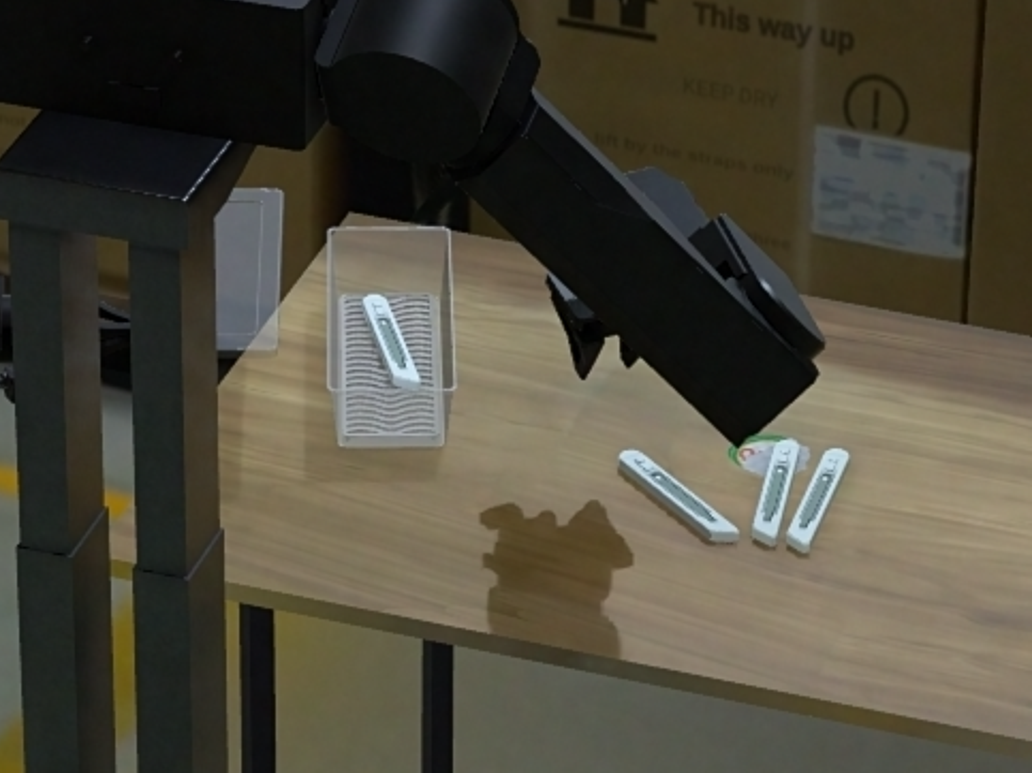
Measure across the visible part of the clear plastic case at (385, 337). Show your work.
Physical size ≈ 11.1 cm
Opposite edges: (326, 337), (454, 337)
Size in pixels = 454 - 326 = 128 px
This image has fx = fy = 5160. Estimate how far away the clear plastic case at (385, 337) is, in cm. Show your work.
Depth = focal length · physical size / size in pixels = 5160 · 11.1 / 128 = 447.5 cm
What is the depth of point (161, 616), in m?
3.87
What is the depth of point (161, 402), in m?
3.78
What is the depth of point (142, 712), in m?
3.91
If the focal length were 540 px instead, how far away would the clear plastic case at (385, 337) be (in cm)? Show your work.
Depth = focal length · physical size / size in pixels = 540 · 11.1 / 128 = 46.8 cm
